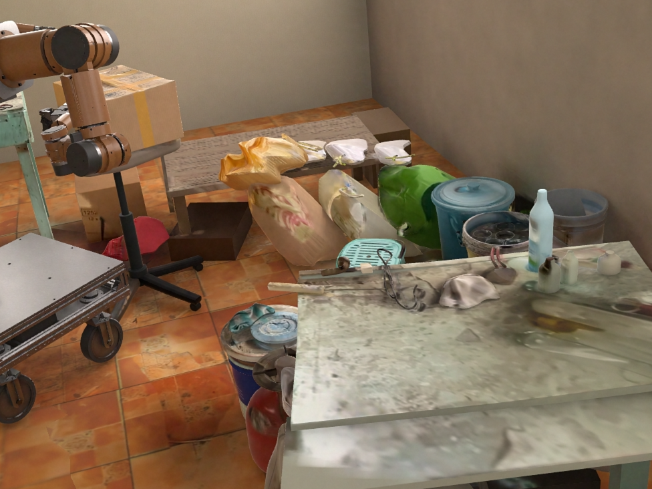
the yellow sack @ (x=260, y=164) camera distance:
3.56 metres
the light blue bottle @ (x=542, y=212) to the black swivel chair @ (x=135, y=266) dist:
1.90 metres
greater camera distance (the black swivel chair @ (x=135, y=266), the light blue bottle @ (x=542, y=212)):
The black swivel chair
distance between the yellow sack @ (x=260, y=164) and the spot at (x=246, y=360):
1.13 metres
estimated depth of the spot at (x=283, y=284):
2.40 metres
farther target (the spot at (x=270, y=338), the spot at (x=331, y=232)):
The spot at (x=331, y=232)
